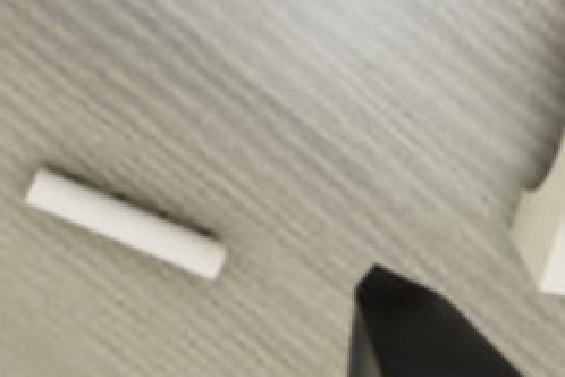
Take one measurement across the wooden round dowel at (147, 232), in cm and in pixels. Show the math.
Actual span ≈ 4.8 cm
Edge pixels: (30, 184), (222, 263)
Span in the image = √((222 − 30)² + (263 − 184)²) = 208 px
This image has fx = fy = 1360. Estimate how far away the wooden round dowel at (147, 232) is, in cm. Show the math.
Depth = focal length × actual span ÷ span in the image = 1360 × 4.8 ÷ 208 = 31.4 cm
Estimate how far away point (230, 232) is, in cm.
32.4
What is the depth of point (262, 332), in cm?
33.3
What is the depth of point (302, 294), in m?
0.329
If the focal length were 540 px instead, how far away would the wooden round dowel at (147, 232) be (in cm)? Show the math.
Depth = focal length × actual span ÷ span in the image = 540 × 4.8 ÷ 208 = 12.5 cm
